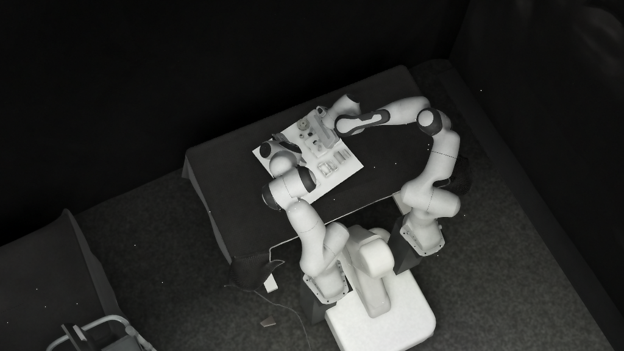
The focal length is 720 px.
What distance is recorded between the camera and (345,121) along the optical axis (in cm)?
316.1

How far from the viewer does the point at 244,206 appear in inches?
132.42

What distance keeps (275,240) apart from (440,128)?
0.913m

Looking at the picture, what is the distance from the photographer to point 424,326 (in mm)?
3727

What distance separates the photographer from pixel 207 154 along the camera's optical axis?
3464mm

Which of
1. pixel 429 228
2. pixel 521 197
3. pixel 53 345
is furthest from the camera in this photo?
pixel 521 197

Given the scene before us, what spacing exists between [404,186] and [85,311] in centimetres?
150.7

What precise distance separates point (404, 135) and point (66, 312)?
177.1cm

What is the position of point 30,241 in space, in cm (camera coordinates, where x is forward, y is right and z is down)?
(330.2, -129.4, 30.1)

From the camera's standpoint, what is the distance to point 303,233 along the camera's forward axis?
278.5 cm

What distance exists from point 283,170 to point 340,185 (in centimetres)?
67.1

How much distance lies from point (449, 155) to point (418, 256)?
1.811ft

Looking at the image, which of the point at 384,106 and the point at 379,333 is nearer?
the point at 384,106

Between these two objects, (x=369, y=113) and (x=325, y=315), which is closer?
(x=369, y=113)

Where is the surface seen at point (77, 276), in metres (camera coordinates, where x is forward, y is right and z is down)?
(3.245, -1.060, 0.455)

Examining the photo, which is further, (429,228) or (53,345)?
(429,228)

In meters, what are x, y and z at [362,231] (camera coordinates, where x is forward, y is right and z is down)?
(3.484, 0.247, 0.270)

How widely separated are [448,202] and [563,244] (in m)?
1.483

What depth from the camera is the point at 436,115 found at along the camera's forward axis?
9.764 feet

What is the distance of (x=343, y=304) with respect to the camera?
3.761 m

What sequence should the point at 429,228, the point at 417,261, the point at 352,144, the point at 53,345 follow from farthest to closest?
1. the point at 417,261
2. the point at 352,144
3. the point at 429,228
4. the point at 53,345

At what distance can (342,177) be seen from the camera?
134.91 inches

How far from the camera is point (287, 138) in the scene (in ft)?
11.483
